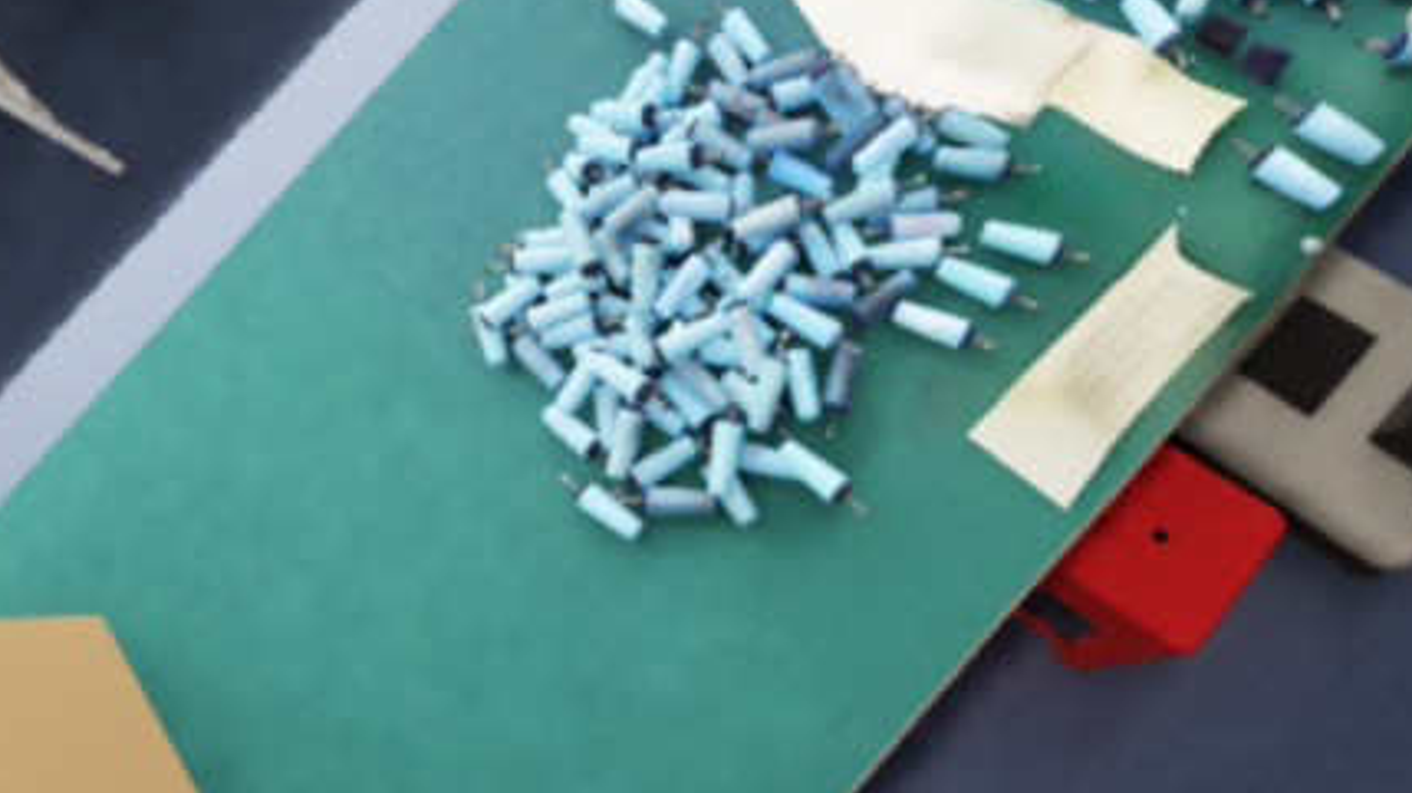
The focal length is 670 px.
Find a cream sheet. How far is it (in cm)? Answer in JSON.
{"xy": [1012, 67], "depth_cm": 89.8}
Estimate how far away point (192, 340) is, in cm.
107.1
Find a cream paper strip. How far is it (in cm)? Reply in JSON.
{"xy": [1170, 120], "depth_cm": 84.8}
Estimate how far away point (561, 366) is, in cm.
94.2
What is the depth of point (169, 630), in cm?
97.8
